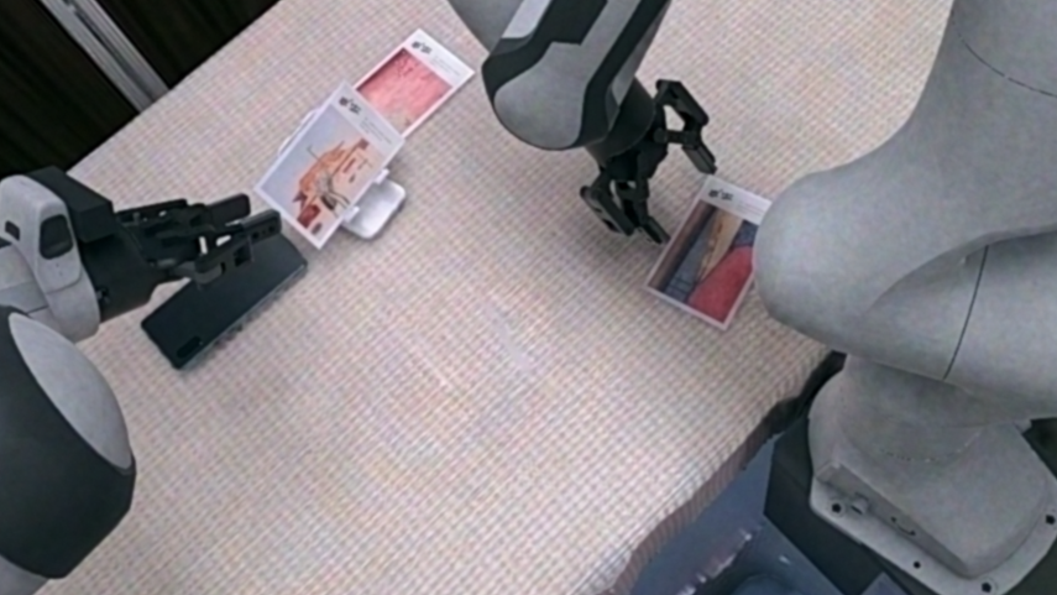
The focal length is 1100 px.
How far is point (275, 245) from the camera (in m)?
1.098
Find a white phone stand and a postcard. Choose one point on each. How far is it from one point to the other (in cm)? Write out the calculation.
White phone stand: pixel (378, 209), depth ≈ 110.5 cm
Postcard: pixel (351, 140), depth ≈ 106.9 cm
Difference across the image ≈ 6.9 cm
Depth difference = 110.5 - 106.9 = 3.6 cm
Distance = √(difference across the image² + depth difference²) = √(6.9² + 3.6²) = 7.8 cm
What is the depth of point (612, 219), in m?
0.964
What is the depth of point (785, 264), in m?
0.634
